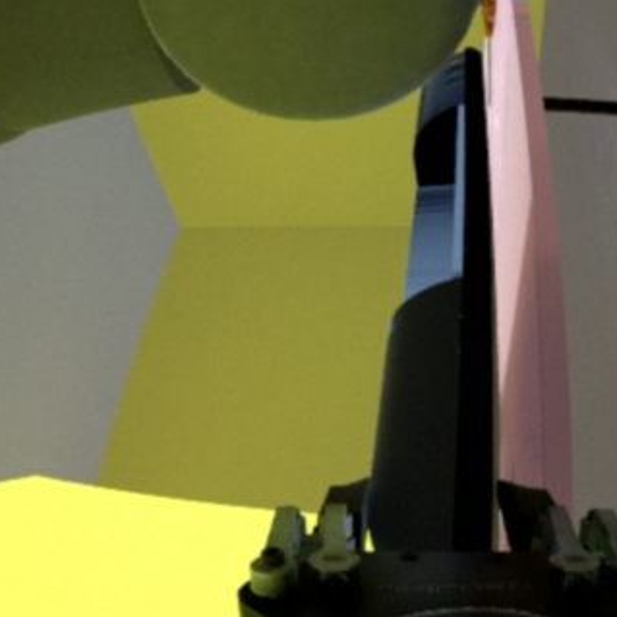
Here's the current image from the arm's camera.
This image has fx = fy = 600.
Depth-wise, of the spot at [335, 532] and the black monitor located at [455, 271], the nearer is the spot at [335, 532].
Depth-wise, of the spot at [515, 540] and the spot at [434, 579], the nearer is the spot at [434, 579].
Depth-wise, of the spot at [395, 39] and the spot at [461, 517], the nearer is the spot at [461, 517].
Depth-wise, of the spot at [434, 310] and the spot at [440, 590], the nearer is the spot at [440, 590].
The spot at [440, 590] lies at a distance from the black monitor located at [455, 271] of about one hundred forty-one millimetres.
